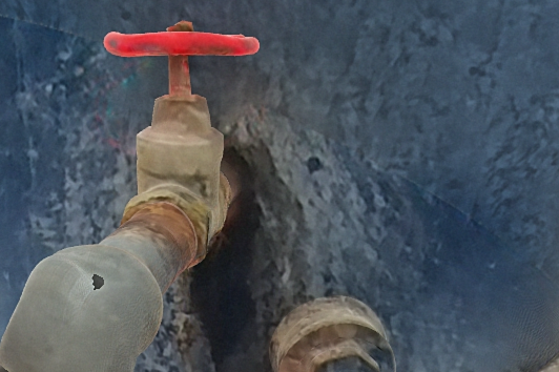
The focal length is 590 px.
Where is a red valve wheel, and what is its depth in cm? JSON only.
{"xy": [160, 46], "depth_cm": 19.8}
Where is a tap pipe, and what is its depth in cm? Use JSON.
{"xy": [173, 213], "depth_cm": 20.8}
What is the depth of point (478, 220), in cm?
32.6
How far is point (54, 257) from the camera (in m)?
0.142
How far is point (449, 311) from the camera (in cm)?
33.6
